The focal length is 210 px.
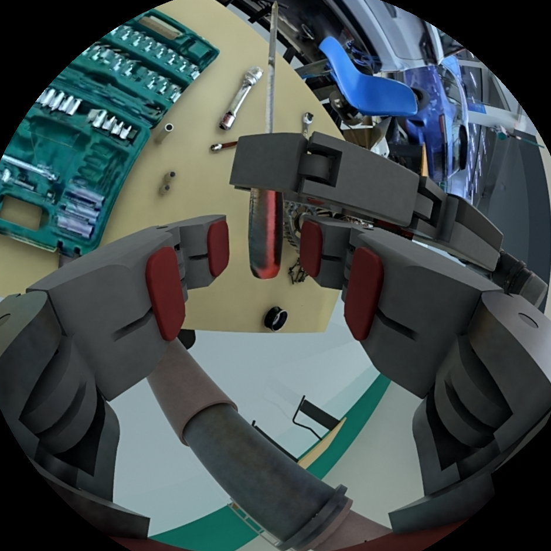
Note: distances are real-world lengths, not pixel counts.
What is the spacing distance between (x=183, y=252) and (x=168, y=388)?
420 mm

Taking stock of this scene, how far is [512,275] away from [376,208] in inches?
11.74

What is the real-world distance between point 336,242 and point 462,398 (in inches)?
3.45

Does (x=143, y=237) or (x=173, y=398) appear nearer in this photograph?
(x=143, y=237)

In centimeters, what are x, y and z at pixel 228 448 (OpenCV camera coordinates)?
(-7.9, 29.0, 25.9)

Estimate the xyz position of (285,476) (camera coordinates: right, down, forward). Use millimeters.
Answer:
(15, 309, 216)

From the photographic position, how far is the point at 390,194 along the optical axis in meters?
0.104

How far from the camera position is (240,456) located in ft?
0.809

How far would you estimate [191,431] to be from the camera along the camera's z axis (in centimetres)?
29.5

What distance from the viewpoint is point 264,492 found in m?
0.189

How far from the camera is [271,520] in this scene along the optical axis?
14.8cm

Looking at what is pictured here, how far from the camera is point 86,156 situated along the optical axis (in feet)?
0.502

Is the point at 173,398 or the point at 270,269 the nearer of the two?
the point at 270,269

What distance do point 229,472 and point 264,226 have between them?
365 mm

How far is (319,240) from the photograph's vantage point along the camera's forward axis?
0.105 m

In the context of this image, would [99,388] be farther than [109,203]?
No

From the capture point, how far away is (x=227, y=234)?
12.8 cm

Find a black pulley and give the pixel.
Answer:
(279,317)
